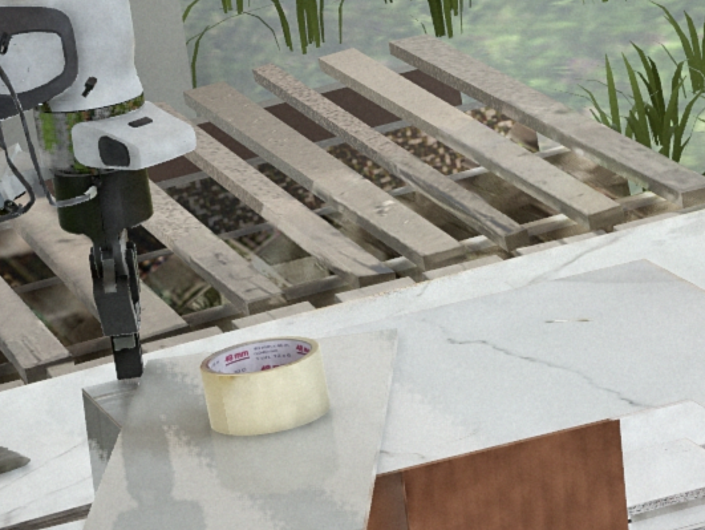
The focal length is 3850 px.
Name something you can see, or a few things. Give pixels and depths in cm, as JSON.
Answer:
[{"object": "pale yellow tape roll", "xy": [263, 396], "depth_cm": 283.4}, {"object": "light grey rectangular tile", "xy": [173, 453], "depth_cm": 282.9}]

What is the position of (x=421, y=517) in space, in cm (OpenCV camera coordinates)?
(5.3, 19.4, 295.1)

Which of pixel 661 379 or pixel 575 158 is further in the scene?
pixel 575 158

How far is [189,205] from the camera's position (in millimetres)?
5031

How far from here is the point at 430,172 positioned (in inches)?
185.92

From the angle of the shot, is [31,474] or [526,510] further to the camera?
[31,474]

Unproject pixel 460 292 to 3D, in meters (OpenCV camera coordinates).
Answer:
(0.119, 0.031, 4.245)

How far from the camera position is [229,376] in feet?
9.31

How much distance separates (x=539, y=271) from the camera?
4.27 m

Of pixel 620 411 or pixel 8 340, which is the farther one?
pixel 8 340

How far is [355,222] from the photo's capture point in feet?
15.25

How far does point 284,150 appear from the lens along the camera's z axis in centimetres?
498.4

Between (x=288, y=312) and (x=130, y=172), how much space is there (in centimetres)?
132.5

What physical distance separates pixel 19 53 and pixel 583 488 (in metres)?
0.55

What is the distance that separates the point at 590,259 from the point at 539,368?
1359 mm

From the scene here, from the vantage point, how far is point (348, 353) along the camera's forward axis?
118.78 inches

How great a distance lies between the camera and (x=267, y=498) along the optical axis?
2692 mm

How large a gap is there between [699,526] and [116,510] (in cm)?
77.0
